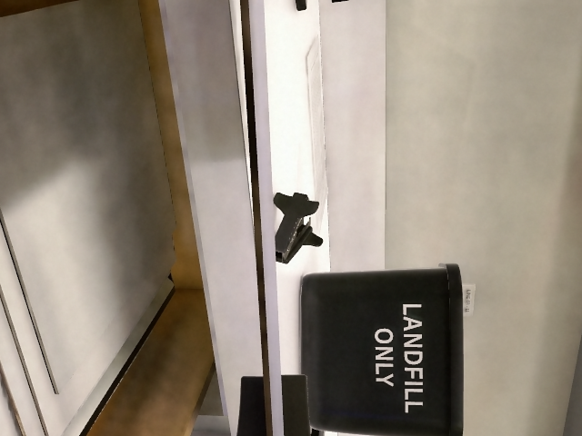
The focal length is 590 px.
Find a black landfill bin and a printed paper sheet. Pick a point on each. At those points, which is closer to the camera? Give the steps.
Black landfill bin: at (386, 364), depth ≈ 60.9 cm
Printed paper sheet: at (319, 153), depth ≈ 85.7 cm
Depths: 60.9 < 85.7
Closer to the camera: black landfill bin
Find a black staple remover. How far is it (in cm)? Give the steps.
Position in the image: (289, 236)
Edge pixels: (297, 192), (299, 249)
Span in the image = √((299 − 297)² + (249 − 192)²) = 57 px
Physical span ≈ 4.7 cm
Depth = focal length × physical span / span in the image = 590 × 4.7 / 57 = 48.6 cm
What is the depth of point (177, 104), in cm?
41.5
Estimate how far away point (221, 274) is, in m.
0.420
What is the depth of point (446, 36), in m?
0.904
